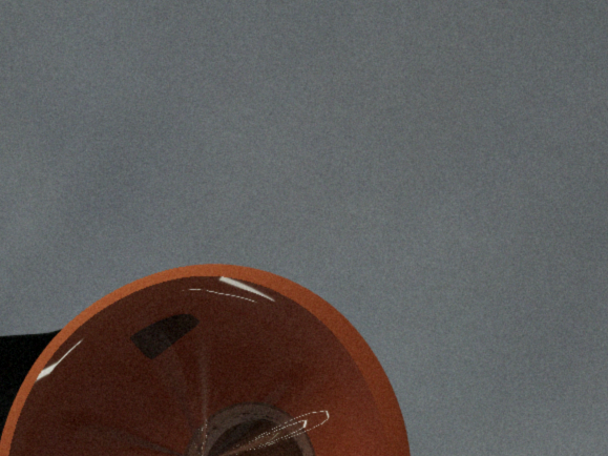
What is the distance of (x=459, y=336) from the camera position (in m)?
0.547

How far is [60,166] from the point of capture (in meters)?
0.671

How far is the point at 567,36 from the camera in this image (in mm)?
470

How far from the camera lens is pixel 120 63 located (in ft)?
2.029

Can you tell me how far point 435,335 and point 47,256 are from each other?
40.0 cm

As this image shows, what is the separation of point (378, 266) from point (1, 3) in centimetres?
43.7

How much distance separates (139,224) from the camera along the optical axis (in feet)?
2.126

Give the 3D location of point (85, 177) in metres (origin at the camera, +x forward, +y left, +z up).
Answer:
(0.661, 0.209, 0.049)

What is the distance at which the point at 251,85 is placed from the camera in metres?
0.572

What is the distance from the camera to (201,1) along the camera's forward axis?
22.59 inches

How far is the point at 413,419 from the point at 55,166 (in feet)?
1.354

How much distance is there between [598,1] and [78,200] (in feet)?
1.587

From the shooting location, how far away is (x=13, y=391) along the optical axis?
13.8cm

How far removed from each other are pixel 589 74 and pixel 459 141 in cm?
10.0

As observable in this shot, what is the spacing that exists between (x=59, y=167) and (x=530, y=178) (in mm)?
439

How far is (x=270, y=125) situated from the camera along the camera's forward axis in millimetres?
573

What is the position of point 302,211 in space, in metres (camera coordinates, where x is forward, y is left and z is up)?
(0.577, 0.001, 0.014)

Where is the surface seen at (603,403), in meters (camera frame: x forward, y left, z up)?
(0.515, -0.225, -0.132)
